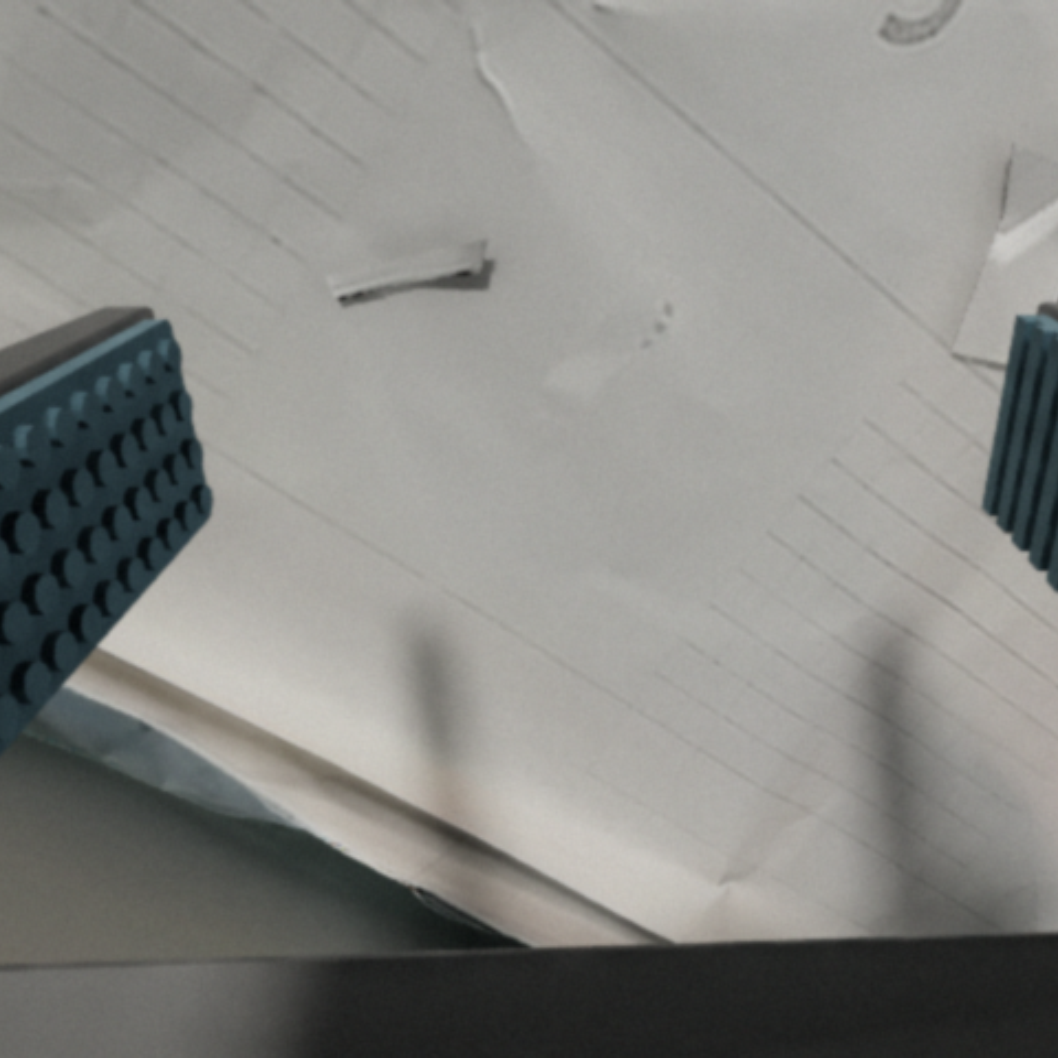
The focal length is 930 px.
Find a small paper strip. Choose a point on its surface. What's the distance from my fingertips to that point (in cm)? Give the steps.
Where the fingertips would meet: pixel (605, 379), depth ≈ 11.2 cm
Small paper strip: pixel (419, 265), depth ≈ 16.4 cm
Forward = object depth − fingertip depth = 16.4 − 11.2 = 5.2 cm
Right of the fingertips ≈ -3.5 cm
Down from the fingertips ≈ -2.8 cm
Distance = √(forward² + right² + down²) = √(5.2² + (-3.5)² + (-2.8)²) = 6.9 cm
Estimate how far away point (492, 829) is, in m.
0.206
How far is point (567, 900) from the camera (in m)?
0.219
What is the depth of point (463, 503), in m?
0.183
